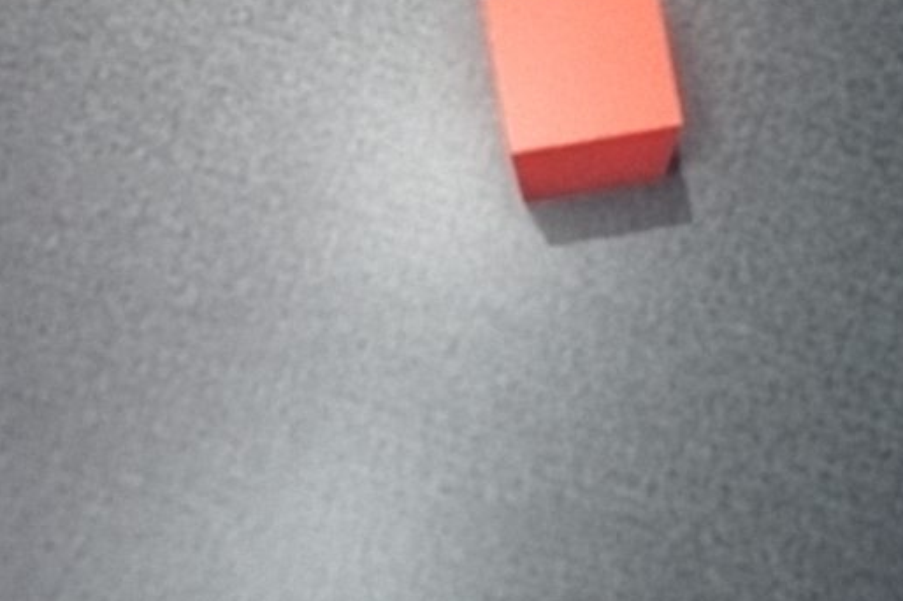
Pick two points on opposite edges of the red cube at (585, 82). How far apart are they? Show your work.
Physical size ≈ 3.0 cm
Edges: (499, 98), (670, 67)
Size in the image = √((670 − 499)² + (98 − 67)²) = 174 px
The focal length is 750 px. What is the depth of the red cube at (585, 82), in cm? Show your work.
Depth = focal length × physical size / size in the image = 750 × 3.0 / 174 = 12.9 cm
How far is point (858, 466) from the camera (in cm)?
14.9
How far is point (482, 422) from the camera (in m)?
0.152
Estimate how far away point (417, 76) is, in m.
0.160
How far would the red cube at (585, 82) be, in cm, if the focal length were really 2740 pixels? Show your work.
Depth = focal length × physical size / size in the image = 2740 × 3.0 / 174 = 47.2 cm
